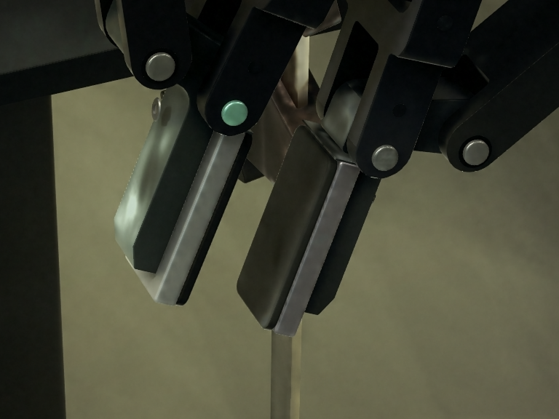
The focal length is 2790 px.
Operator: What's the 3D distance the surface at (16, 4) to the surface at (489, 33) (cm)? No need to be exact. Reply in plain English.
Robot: approx 54 centimeters
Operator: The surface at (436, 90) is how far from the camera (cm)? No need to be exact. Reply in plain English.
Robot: It's roughly 56 centimeters from the lens.
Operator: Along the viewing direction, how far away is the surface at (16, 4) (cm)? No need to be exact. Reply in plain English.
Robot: About 108 centimeters from the camera.
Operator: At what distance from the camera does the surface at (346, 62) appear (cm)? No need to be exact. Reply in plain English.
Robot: It's roughly 55 centimeters from the lens.
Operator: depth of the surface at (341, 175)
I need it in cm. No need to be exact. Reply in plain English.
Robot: Depth: 55 centimeters.
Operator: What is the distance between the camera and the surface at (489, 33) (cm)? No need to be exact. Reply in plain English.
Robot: Its depth is about 56 centimeters.
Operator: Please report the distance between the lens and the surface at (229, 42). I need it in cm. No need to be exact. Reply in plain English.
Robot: Depth: 53 centimeters.
